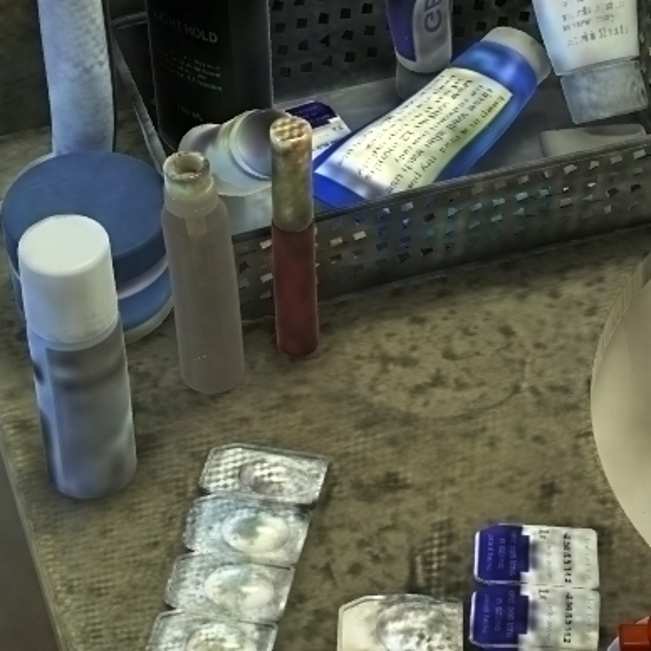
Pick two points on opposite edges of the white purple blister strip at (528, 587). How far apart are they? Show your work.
True span: about 4.3 cm
Edge pixels: (483, 587), (600, 587)
Apparent span = 600 - 483 = 117 px
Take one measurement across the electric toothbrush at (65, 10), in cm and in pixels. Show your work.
True span: about 2.9 cm
Edge pixels: (38, 13), (108, 6)
Apparent span = sqrt((108 - 38)^2 + (13 - 6)^2) = 70 px
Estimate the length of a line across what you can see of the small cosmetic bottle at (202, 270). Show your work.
True span: about 2.6 cm
Edge pixels: (169, 275), (234, 267)
Apparent span = sqrt((234 - 169)^2 + (275 - 267)^2) = 65 px
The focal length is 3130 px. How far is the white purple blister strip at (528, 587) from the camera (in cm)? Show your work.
Distance from the camera = focal length * true span / apparent span = 3130 * 4.3 / 117 = 115.0 cm
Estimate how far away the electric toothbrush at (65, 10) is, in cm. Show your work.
Distance from the camera = focal length * true span / apparent span = 3130 * 2.9 / 70 = 129.7 cm
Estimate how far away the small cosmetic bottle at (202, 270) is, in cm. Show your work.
Distance from the camera = focal length * true span / apparent span = 3130 * 2.6 / 65 = 125.2 cm
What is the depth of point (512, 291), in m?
1.297
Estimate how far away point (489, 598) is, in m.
1.143
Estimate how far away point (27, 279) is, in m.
1.160
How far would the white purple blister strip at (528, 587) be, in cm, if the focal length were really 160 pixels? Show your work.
Distance from the camera = focal length * true span / apparent span = 160 * 4.3 / 117 = 5.9 cm
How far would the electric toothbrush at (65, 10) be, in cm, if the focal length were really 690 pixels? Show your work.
Distance from the camera = focal length * true span / apparent span = 690 * 2.9 / 70 = 28.6 cm
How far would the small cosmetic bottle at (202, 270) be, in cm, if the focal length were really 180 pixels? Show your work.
Distance from the camera = focal length * true span / apparent span = 180 * 2.6 / 65 = 7.2 cm
